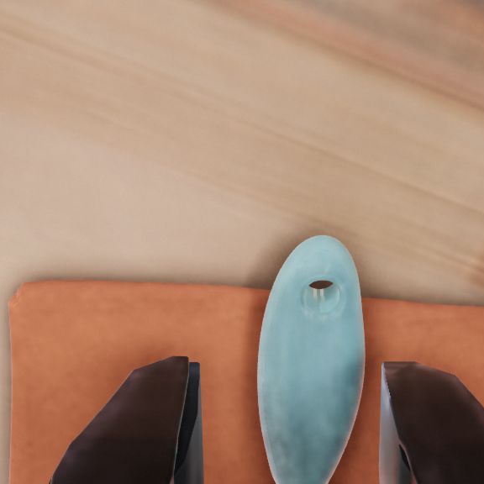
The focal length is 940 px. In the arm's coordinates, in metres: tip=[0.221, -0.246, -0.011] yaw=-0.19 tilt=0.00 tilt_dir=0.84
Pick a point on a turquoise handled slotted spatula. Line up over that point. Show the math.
Turquoise handled slotted spatula: pixel (303, 365)
Spot straight below the gripper: (292, 395)
Gap right in the picture ≈ 0.003 m
Gap up in the picture ≈ 0.007 m
Picture right, in the arm's axes = (cos(yaw), sin(yaw)) = (cos(-0.19), sin(-0.19)) = (0.982, -0.189)
Picture up, in the arm's axes = (-sin(yaw), cos(yaw)) = (0.189, 0.982)
Move = gap right × picture right + gap up × picture up = 0.003 × (0.982, -0.189) + 0.007 × (0.189, 0.982) = (0.004, 0.006) m
New position = tip + move = (0.221, -0.246) + (0.004, 0.006) = (0.225, -0.240) m
Length of the move = √(0.004² + 0.006²) = 0.007 m
Lined up already (within 0.02 m)? 0.007 < 0.02, so yes
